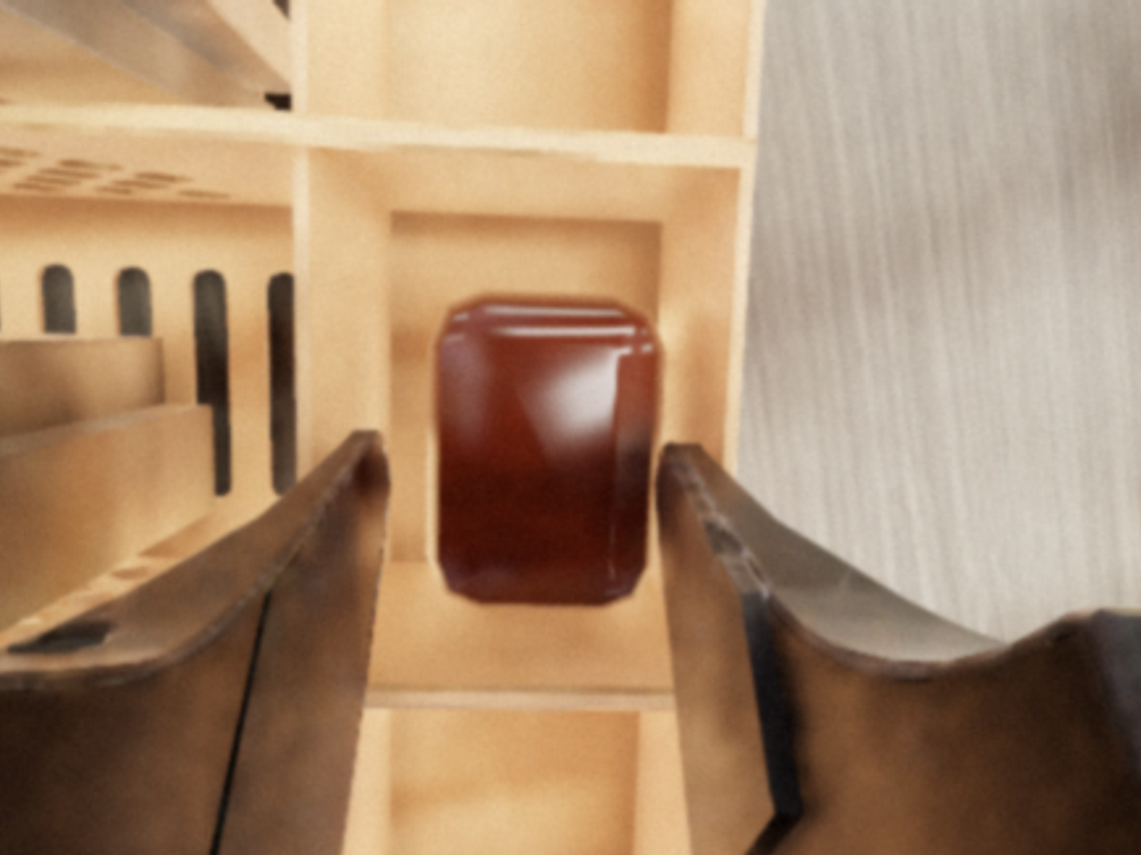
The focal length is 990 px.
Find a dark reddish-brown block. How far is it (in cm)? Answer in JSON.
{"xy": [578, 483], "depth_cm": 15.5}
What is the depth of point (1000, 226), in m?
0.23
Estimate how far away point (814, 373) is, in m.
0.23
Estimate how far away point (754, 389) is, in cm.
23.3
